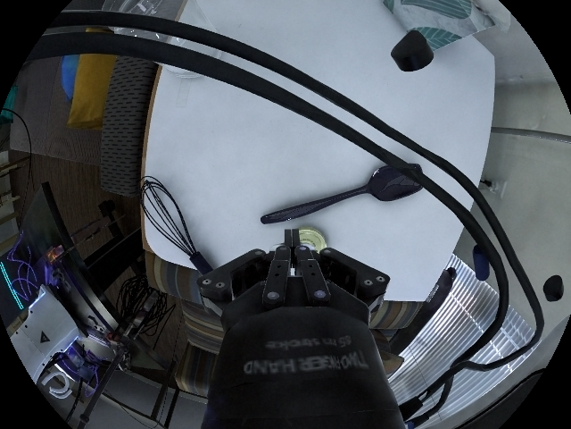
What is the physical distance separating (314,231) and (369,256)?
11.6cm

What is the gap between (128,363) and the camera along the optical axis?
1.166 feet

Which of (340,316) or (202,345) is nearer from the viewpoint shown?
(340,316)

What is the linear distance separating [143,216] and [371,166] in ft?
1.38

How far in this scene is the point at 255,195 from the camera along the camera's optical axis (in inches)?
11.60

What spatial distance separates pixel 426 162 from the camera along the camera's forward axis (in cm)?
27.7

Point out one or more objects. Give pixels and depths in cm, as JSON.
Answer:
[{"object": "dark spoon", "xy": [399, 186], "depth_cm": 28.1}, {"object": "dark whisk", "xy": [196, 257], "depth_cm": 30.0}, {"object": "thin grey pole", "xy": [501, 130], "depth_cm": 28.6}]

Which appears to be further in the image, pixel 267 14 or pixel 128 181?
pixel 128 181

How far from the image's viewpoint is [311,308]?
0.235 ft

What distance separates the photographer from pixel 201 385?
646 mm

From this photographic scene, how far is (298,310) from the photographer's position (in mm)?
71

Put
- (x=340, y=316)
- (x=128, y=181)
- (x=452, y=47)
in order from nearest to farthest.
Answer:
1. (x=340, y=316)
2. (x=452, y=47)
3. (x=128, y=181)

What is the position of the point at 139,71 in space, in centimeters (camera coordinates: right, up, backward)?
(-28.0, 27.5, -26.3)

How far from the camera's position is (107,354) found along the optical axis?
0.40 metres

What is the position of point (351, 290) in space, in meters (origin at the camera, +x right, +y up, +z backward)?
(0.048, -0.055, -0.140)

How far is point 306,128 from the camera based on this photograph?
0.865ft

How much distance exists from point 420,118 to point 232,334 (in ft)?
1.16

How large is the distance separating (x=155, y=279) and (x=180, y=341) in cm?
150.3
